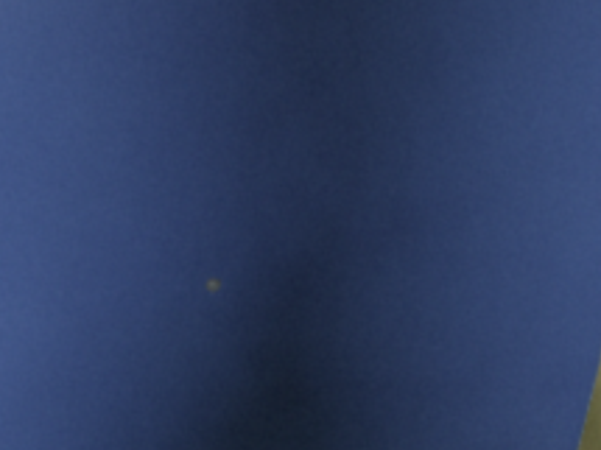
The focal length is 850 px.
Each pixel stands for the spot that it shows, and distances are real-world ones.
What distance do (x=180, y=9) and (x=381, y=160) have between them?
2.0 cm

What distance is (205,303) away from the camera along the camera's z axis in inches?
2.83

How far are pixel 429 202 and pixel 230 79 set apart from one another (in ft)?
0.063

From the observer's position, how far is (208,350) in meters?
0.073

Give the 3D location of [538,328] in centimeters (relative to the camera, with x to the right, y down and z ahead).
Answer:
(2.0, 0.9, 7.7)

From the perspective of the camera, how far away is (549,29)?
0.068 m

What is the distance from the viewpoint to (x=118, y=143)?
0.066 meters

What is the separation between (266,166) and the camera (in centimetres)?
6.9

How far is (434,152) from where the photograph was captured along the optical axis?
70 mm

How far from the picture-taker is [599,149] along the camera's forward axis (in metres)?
0.072

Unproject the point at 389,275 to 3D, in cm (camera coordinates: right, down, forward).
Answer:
(0.7, 0.4, 7.3)

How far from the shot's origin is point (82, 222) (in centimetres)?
6.8

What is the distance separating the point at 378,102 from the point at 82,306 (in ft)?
0.096

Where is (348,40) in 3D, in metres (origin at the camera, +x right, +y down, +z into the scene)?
(0.003, -0.014, 0.066)

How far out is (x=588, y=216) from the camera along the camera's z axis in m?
0.074

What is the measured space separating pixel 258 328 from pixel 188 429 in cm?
1.2
